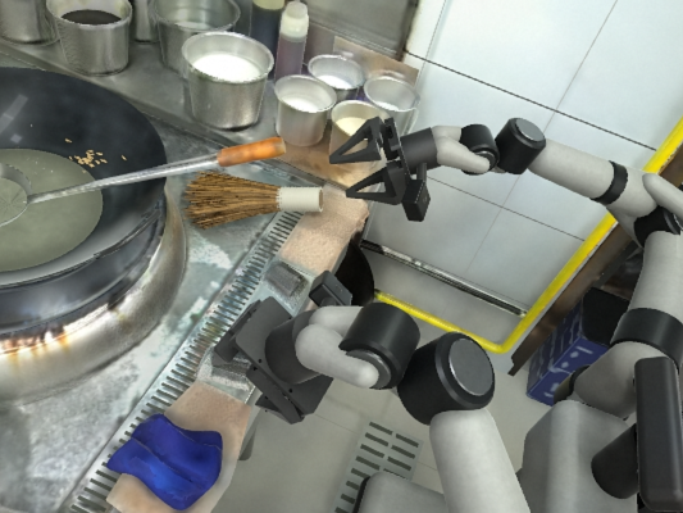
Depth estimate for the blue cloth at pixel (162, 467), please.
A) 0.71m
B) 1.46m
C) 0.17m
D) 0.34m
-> A
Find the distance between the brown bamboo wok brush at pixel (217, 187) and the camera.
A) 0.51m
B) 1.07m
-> B
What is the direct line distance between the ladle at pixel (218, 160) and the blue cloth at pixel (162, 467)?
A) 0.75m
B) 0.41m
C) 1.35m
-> B
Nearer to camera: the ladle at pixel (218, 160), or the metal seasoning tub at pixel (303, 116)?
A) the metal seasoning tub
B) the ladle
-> B
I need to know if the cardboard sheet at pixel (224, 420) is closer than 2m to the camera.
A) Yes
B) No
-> A
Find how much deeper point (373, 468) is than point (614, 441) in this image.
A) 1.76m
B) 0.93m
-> B
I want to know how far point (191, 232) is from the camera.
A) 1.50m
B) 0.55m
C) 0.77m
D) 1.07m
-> D
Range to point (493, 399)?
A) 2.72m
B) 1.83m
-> B
